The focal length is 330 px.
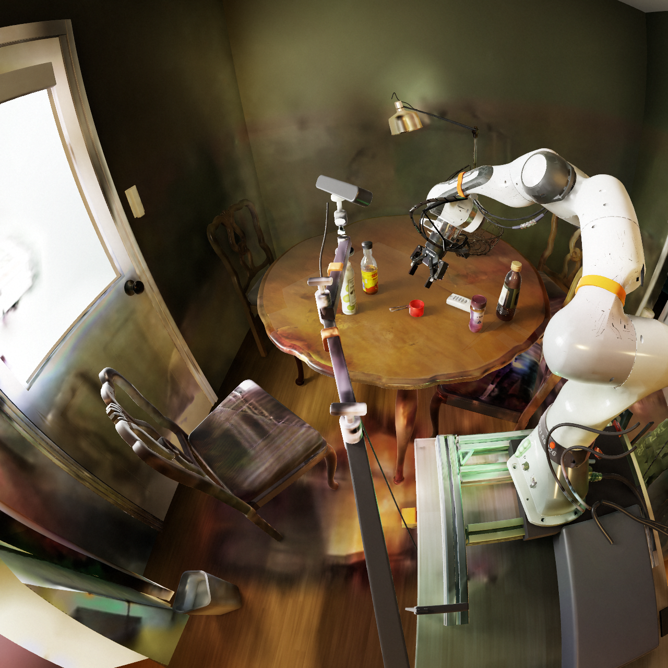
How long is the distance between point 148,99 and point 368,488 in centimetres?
171.7

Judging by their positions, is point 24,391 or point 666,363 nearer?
point 666,363

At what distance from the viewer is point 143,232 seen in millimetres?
1235

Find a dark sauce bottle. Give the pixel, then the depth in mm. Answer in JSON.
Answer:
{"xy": [510, 297], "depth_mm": 929}

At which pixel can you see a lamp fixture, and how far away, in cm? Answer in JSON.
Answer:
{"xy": [412, 121], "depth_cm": 157.4}

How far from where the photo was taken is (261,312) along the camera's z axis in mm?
1197

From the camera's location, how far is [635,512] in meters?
0.406

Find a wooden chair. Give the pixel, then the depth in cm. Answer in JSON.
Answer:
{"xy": [253, 474], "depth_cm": 99.9}

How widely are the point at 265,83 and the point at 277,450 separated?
2.293 m

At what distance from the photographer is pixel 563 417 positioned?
440mm

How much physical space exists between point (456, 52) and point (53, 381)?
2.697m

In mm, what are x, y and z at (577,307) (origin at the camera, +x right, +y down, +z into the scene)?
(333, -36, 360)

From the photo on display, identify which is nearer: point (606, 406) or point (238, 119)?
point (606, 406)

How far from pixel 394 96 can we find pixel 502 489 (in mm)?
2239

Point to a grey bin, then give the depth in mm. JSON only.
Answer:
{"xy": [194, 600], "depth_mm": 871}

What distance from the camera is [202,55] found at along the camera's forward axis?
1.346 m

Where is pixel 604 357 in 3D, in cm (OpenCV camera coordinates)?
(35.1, 3.0, 32.2)

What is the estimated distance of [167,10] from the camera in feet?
3.085

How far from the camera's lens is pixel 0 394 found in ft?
1.942

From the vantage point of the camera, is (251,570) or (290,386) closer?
(251,570)

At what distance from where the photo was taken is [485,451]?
0.657m
